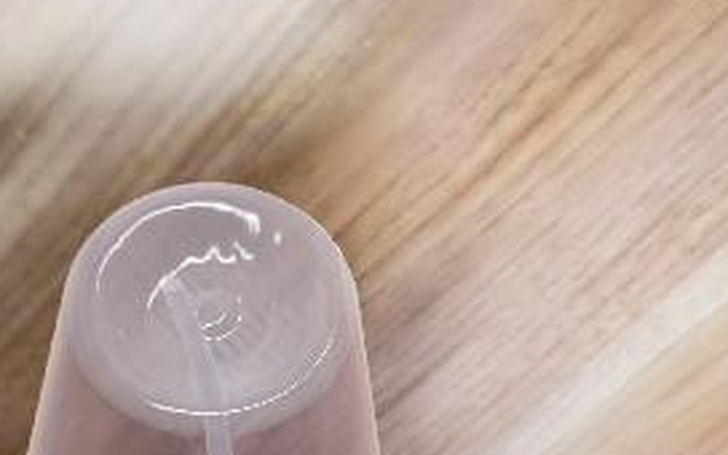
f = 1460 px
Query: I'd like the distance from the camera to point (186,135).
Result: 33.2 cm
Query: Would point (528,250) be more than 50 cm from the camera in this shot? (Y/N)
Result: N
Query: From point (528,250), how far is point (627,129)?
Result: 3.7 cm
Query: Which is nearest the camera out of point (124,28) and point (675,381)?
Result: Point (124,28)
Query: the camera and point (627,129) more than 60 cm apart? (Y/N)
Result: N
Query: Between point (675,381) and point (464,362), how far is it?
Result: 5.3 cm
